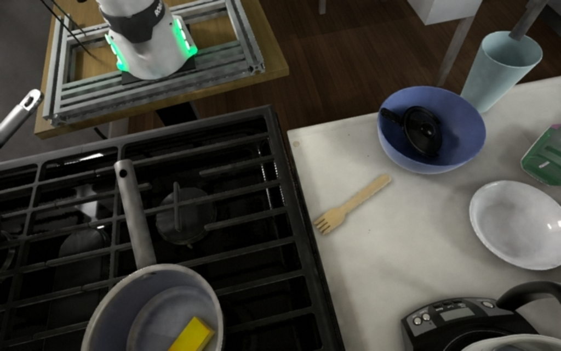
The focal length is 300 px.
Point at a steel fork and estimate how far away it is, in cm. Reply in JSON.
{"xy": [517, 32], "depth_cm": 46.2}
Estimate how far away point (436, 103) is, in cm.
56.0
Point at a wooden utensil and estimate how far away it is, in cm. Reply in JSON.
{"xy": [330, 216], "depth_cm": 50.0}
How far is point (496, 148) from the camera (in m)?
0.545
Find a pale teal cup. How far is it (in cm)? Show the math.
Location: (492, 72)
Endpoints: (478, 48), (513, 85)
Apparent size = √((513 - 478)² + (85 - 48)²) = 51 px
Actual size ≈ 8.5 cm
Distance = focal length · actual size / apparent size = 300 · 8.5 / 51 = 50.0 cm
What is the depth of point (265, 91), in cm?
190.0
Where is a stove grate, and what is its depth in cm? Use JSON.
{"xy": [6, 165], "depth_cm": 56.2}
